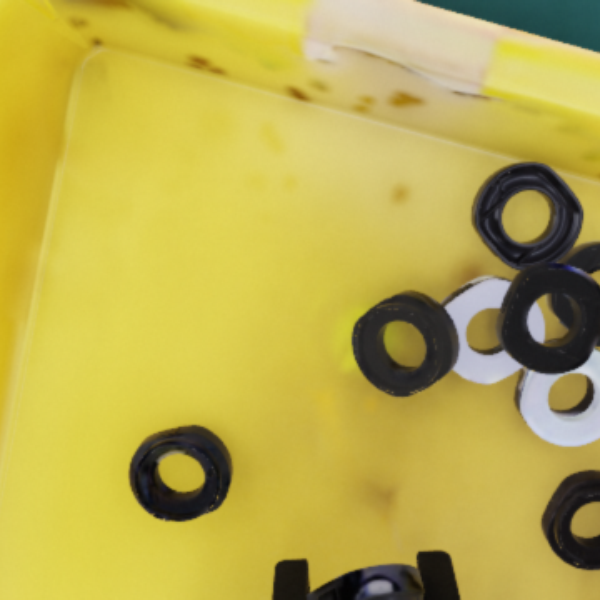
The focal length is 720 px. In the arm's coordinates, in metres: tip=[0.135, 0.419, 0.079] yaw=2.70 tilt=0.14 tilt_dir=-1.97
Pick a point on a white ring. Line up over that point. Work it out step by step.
White ring: at (494, 287)
Going straight down, the gripper lands at: (358, 528)
Error right in the image: about 0.036 m
Error up in the image: about 0.070 m
Image right, in the arm's axes = (cos(yaw), sin(yaw)) = (cos(2.70), sin(2.70)) = (-0.904, 0.427)
Image up, in the arm's axes = (-sin(yaw), cos(yaw)) = (-0.427, -0.904)
Move = error right * image right + error up * image up = 0.036 * (-0.904, 0.427) + 0.070 * (-0.427, -0.904) = (-0.062, -0.048) m
Target = tip + move = (0.135, 0.419) + (-0.062, -0.048) = (0.073, 0.371) m
Length of the move = sqrt((-0.062)^2 + (-0.048)^2) = 0.078 m
Lined up to begin with (within 0.02 m)? 0.078 >= 0.02, so no
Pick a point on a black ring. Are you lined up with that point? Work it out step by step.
Black ring: at (364, 352)
Going straight down, the gripper lands at: (358, 528)
Error right in the image: about 0.003 m
Error up in the image: about 0.055 m
Image right, in the arm's axes = (cos(yaw), sin(yaw)) = (cos(2.70), sin(2.70)) = (-0.904, 0.427)
Image up, in the arm's axes = (-sin(yaw), cos(yaw)) = (-0.427, -0.904)
Move = error right * image right + error up * image up = 0.003 * (-0.904, 0.427) + 0.055 * (-0.427, -0.904) = (-0.026, -0.048) m
Target = tip + move = (0.135, 0.419) + (-0.026, -0.048) = (0.109, 0.371) m
Length of the move = sqrt((-0.026)^2 + (-0.048)^2) = 0.055 m
Lined up (within 0.02 m)? 0.055 >= 0.02, so no
